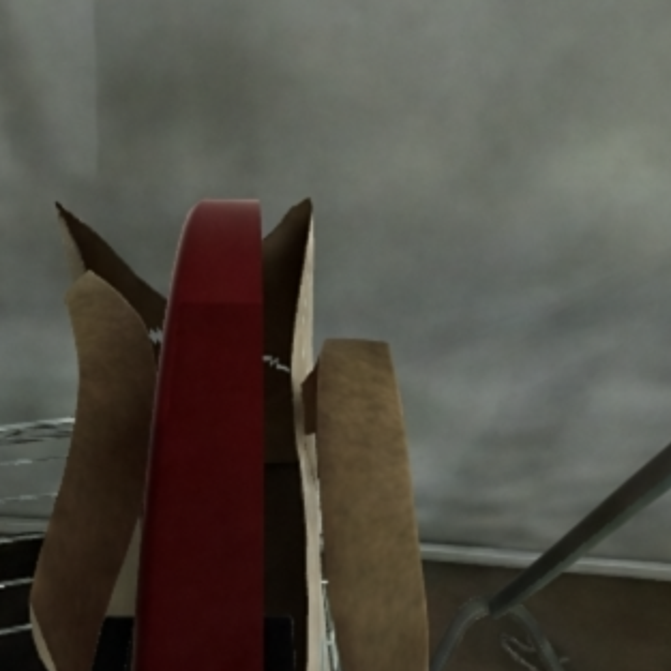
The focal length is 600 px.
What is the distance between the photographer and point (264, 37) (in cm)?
41.1

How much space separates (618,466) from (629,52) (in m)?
0.822

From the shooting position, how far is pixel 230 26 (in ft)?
1.314

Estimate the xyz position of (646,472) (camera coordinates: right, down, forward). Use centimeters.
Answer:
(30.8, 11.3, 74.9)

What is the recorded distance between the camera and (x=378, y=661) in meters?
0.142

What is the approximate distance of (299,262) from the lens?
32.6 cm

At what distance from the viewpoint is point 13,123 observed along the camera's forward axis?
46.6cm

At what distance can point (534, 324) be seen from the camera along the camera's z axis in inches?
30.61

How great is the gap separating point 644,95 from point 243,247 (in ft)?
1.598

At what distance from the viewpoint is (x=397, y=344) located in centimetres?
80.8

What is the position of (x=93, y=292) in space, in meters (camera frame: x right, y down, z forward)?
(-0.076, -0.016, 0.180)

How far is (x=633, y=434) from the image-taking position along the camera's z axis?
103.9cm

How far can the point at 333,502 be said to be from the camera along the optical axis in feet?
0.482

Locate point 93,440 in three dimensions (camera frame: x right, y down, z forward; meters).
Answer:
(-0.054, 0.020, 0.137)
